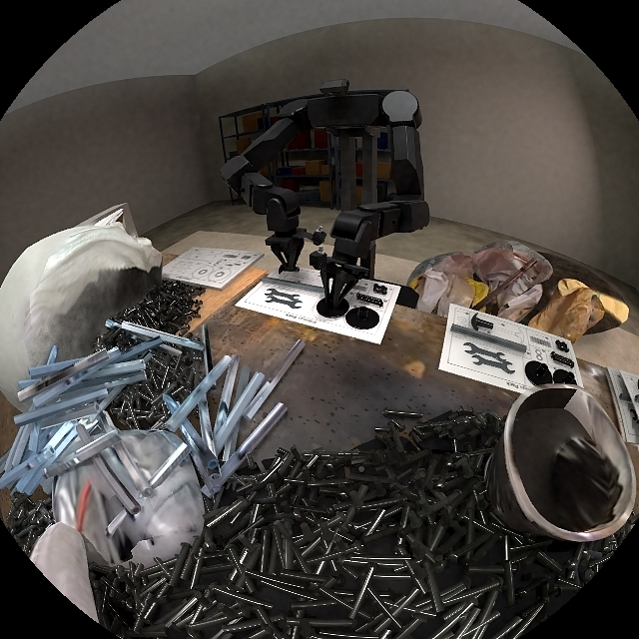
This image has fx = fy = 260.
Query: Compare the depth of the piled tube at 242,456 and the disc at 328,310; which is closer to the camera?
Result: The piled tube
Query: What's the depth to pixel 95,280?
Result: Roughly 386 mm
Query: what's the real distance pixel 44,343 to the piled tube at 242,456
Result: Roughly 394 mm
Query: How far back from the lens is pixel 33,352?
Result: Roughly 237 mm
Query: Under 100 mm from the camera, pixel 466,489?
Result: No
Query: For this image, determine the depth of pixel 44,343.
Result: Roughly 260 mm
